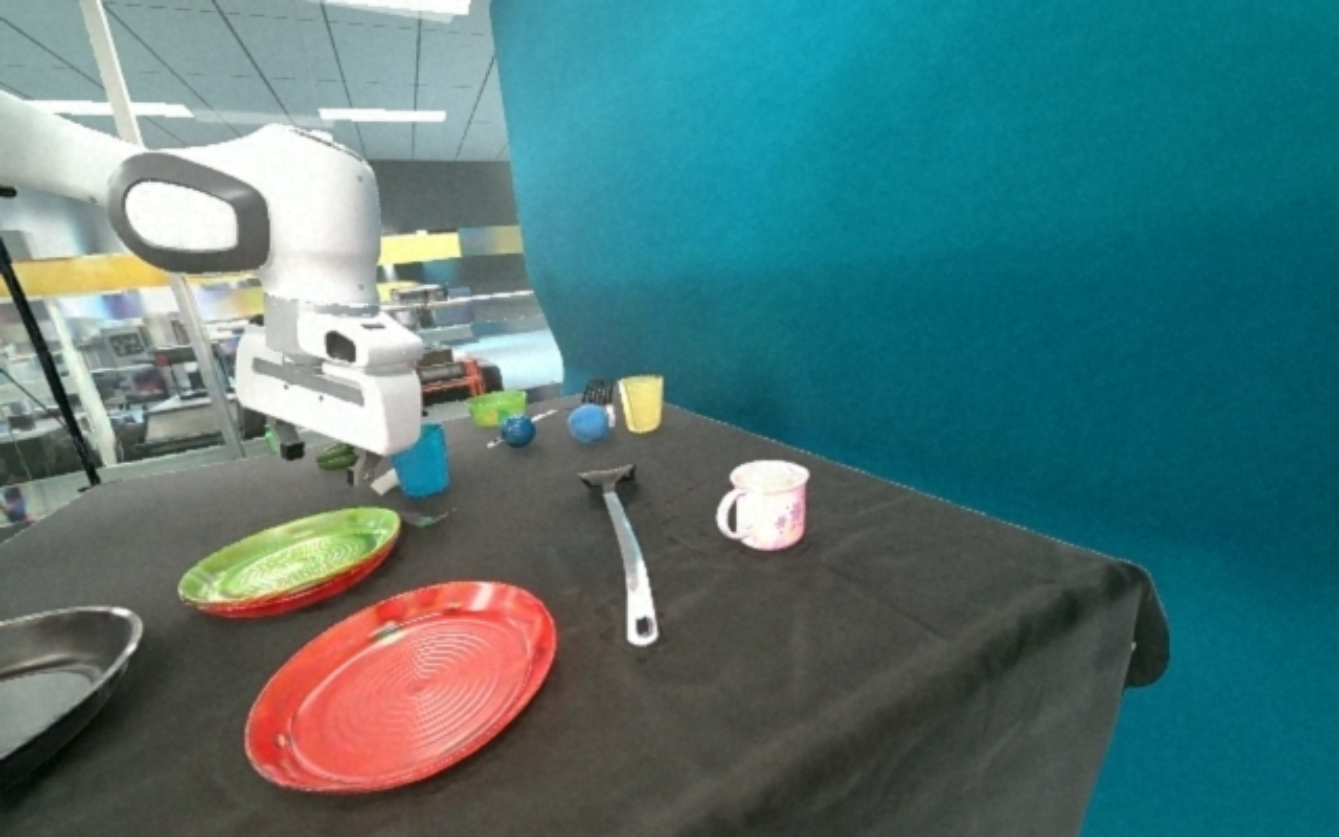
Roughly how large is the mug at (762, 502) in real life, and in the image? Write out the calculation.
Physical size ≈ 9.0 cm
Edges: (757, 548), (767, 460)
Size in the image = √((767 - 757)² + (548 - 460)²) = 89 px
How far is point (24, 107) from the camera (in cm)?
43.5
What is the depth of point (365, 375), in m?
0.446
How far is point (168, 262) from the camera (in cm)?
40.8
